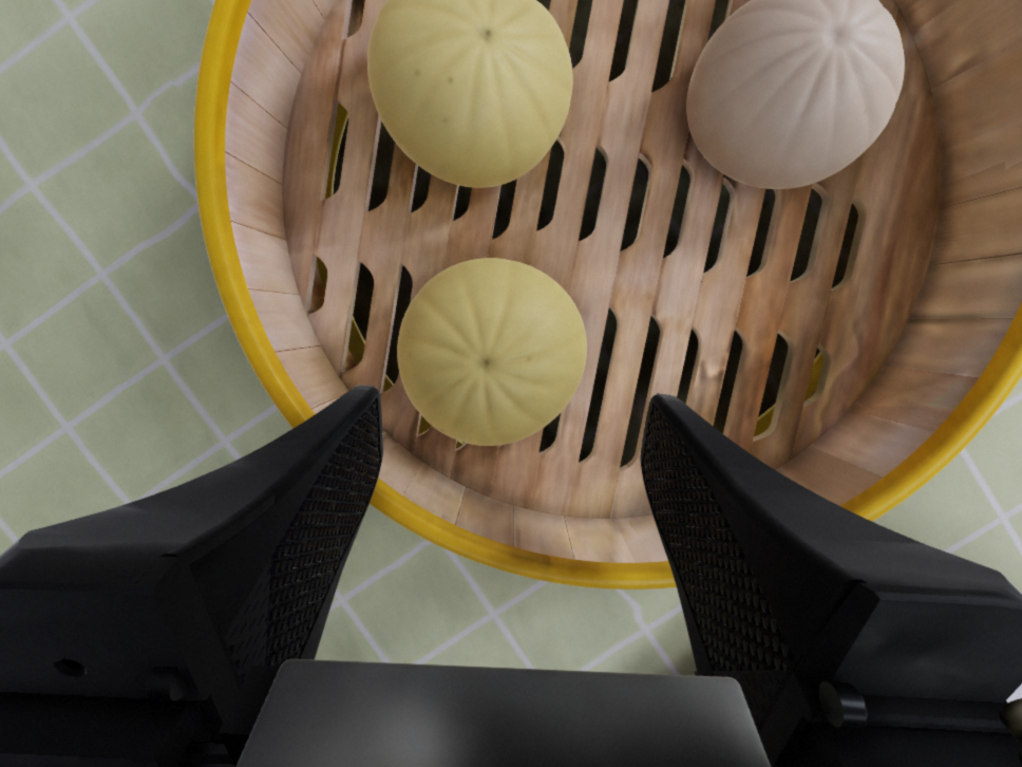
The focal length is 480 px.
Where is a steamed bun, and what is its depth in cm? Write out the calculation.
Position in the image: (783, 104)
Edge pixels: (734, 12), (858, 156)
Size in pixels = √((858 − 734)² + (156 − 12)²) = 190 px
True size ≈ 5.0 cm
Depth = focal length × true size / size in pixels = 480 × 5.0 / 190 = 12.6 cm
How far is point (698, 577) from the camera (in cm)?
8.9
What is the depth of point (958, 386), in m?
0.129
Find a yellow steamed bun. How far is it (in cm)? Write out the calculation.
Position in the image: (455, 339)
Edge pixels: (448, 436), (532, 267)
Size in pixels = √((532 − 448)² + (436 − 267)²) = 189 px
True size ≈ 5.2 cm
Depth = focal length × true size / size in pixels = 480 × 5.2 / 189 = 13.2 cm
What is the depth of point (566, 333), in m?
0.126
